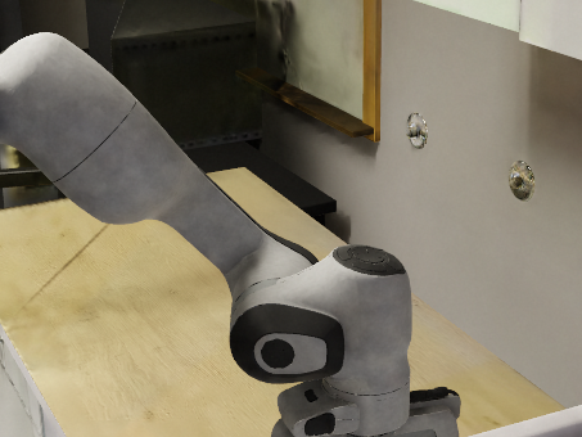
How much distance separates the camera from pixel 352,417? Measure in feet.
4.0 feet.
How much larger is the depth of pixel 296,95 than that of pixel 581,25? Measure in feet.
4.6 feet.
what is distance of pixel 234,255 to the camera
Measure in feet.
4.2 feet.
What is the direct line distance between pixel 352,417 and pixel 296,95? Measure in feet.
6.3 feet.
